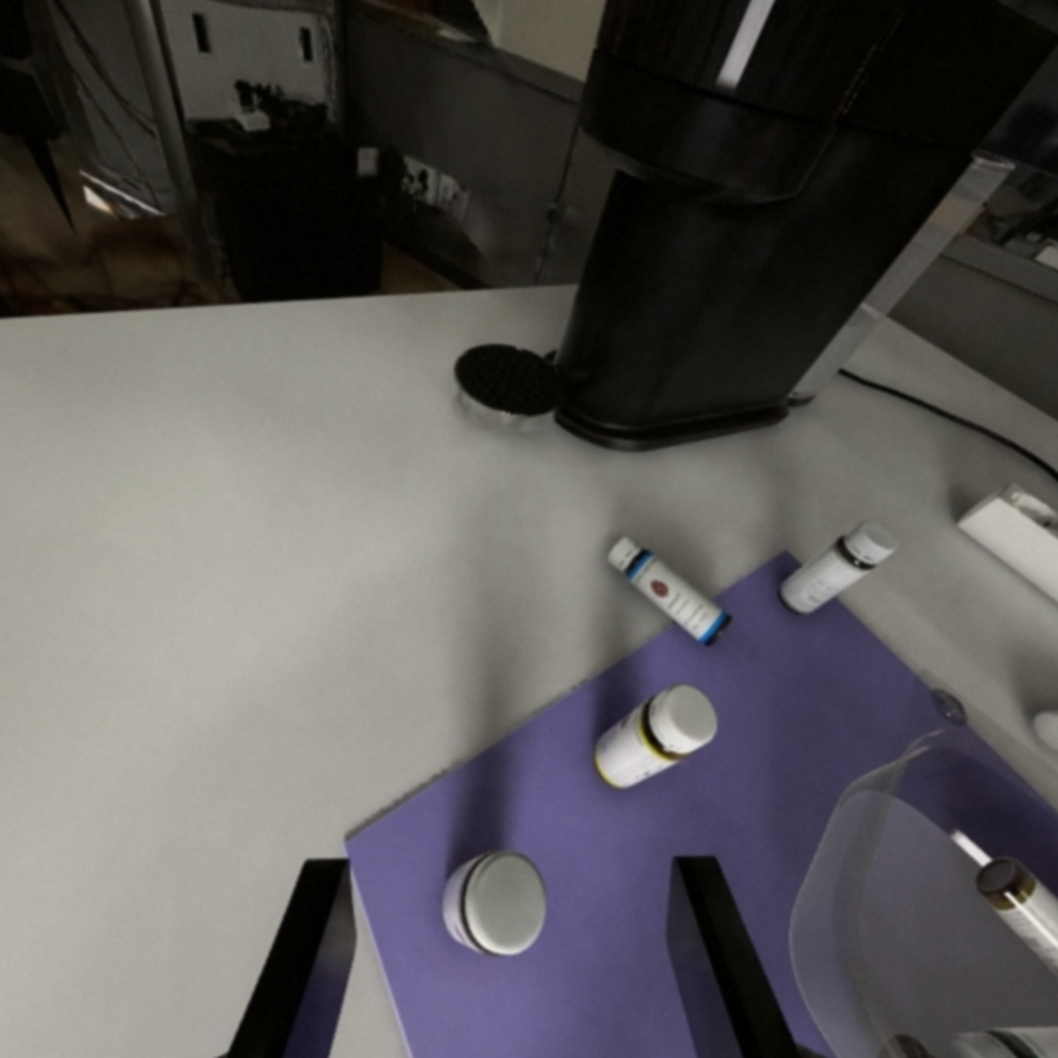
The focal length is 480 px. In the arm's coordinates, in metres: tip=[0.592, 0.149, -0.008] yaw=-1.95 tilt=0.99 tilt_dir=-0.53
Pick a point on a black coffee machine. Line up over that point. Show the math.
Black coffee machine: at (711, 84)
Spot straight below the gripper: (466, 883)
Error right in the image ≈ 0.069 m
Error up in the image ≈ 0.267 m
Image right, in the arm's axes = (cos(yaw), sin(yaw)) = (cos(-1.95), sin(-1.95)) = (-0.370, -0.929)
Image up, in the arm's axes = (-sin(yaw), cos(yaw)) = (0.929, -0.370)
Move = error right × image right + error up × image up = 0.069 × (-0.370, -0.929) + 0.267 × (0.929, -0.370) = (0.223, -0.163) m
New position = tip + move = (0.592, 0.149) + (0.223, -0.163) = (0.815, -0.014) m
Length of the move = √(0.223² + (-0.163)²) = 0.276 m
Lined up before the move (within 0.02 m)? 0.276 ≥ 0.02, so no
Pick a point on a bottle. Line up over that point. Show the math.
Bottle: at (701, 613)
Spot straight below the gripper: (466, 883)
Error right in the image ≈ 0.134 m
Error up in the image ≈ 0.119 m
Image right, in the arm's axes = (cos(yaw), sin(yaw)) = (cos(-1.95), sin(-1.95)) = (-0.370, -0.929)
Image up, in the arm's axes = (-sin(yaw), cos(yaw)) = (0.929, -0.370)
Move = error right × image right + error up × image up = 0.134 × (-0.370, -0.929) + 0.119 × (0.929, -0.370) = (0.061, -0.169) m
New position = tip + move = (0.592, 0.149) + (0.061, -0.169) = (0.653, -0.020) m
Length of the move = √(0.061² + (-0.169)²) = 0.180 m
Lined up before the move (within 0.02 m)? 0.180 ≥ 0.02, so no
